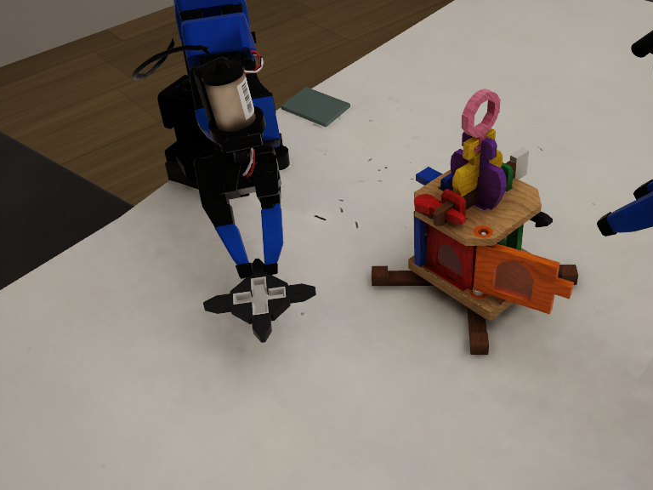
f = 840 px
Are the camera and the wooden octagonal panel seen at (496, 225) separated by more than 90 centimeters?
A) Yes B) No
B

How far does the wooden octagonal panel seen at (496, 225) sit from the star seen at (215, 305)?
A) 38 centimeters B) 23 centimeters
B

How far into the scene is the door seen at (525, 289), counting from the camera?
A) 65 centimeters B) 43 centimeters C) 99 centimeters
A

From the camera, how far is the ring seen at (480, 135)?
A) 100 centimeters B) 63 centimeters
B

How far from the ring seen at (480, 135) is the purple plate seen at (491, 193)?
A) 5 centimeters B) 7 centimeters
A

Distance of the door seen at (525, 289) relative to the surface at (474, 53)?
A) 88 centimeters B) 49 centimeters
B

